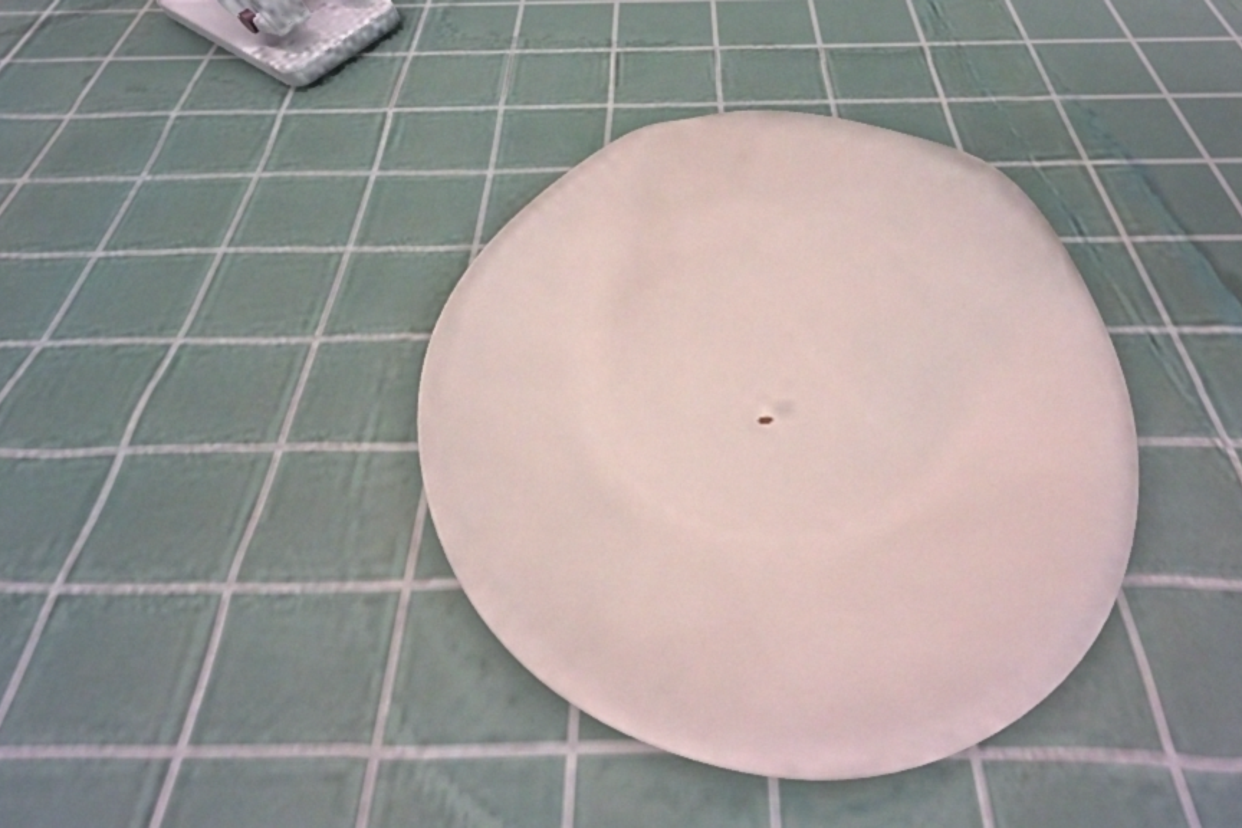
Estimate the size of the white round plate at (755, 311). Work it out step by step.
Real size: about 19.2 cm
Edge pixels: (418, 445), (1136, 445)
Size in pixels = 1136 - 418 = 718 px
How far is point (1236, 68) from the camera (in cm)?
20.5
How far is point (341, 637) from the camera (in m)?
0.12
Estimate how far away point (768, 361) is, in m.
0.15
